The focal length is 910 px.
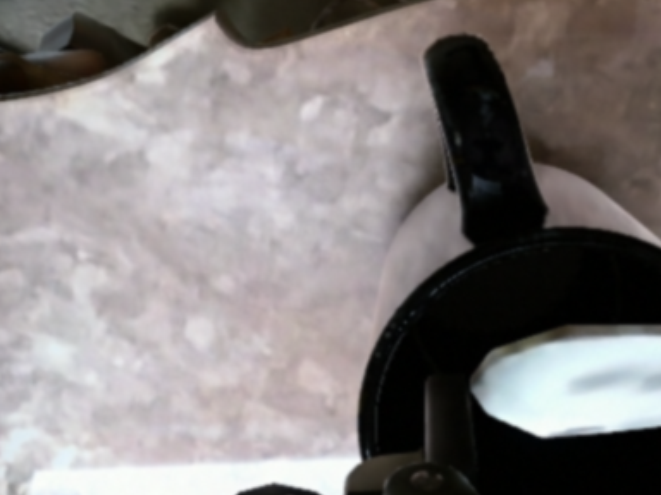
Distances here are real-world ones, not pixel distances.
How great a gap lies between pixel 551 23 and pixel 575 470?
0.408 ft

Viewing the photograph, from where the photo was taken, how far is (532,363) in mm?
150

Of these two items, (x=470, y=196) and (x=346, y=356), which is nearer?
(x=470, y=196)

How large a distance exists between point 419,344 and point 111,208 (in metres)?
0.101

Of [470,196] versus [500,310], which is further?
[500,310]

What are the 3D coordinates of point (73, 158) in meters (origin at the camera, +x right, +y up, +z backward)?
(-0.076, 0.026, -0.275)

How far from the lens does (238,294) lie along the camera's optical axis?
28.1 centimetres

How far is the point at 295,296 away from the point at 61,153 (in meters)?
0.081

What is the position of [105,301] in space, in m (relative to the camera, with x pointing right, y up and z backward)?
(-0.068, -0.017, -0.285)

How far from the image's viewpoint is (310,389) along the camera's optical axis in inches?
11.27

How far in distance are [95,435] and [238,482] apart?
0.047 meters

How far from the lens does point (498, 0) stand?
0.254 meters

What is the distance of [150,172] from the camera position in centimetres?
27.4

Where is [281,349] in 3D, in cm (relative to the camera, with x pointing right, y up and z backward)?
(-1.5, -3.2, -28.4)

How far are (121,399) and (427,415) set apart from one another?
6.59 inches

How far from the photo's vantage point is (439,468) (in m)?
0.122

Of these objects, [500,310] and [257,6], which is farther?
[257,6]

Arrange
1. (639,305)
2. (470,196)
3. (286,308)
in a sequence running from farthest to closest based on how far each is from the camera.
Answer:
(286,308)
(639,305)
(470,196)

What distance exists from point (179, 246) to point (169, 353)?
3.4cm

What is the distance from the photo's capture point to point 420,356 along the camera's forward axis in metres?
0.272

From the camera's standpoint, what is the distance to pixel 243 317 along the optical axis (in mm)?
282

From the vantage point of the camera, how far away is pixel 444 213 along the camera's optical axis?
22.1 cm

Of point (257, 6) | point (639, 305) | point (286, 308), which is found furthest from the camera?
point (257, 6)
